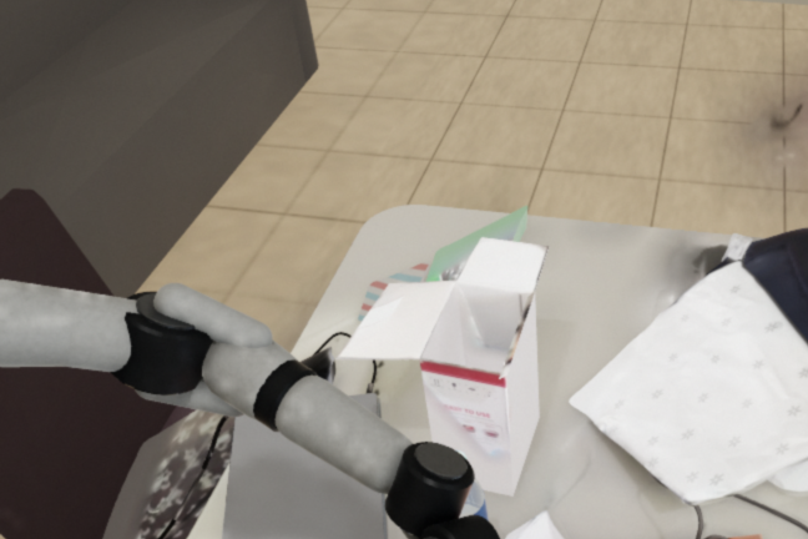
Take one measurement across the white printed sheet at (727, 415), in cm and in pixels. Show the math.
Physical span ≈ 32.7 cm
Endpoints: (650, 325), (796, 496)
Span in pixels = √((796 − 650)² + (496 − 325)²) = 225 px
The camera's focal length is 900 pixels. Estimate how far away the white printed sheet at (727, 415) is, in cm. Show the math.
Distance = focal length × physical span ÷ span in pixels = 900 × 32.7 ÷ 225 = 130.8 cm
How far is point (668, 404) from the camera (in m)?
1.29
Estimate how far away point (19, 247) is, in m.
1.50
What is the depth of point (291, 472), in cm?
122.0
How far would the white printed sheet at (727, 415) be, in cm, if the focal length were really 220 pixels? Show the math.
Distance = focal length × physical span ÷ span in pixels = 220 × 32.7 ÷ 225 = 32.0 cm
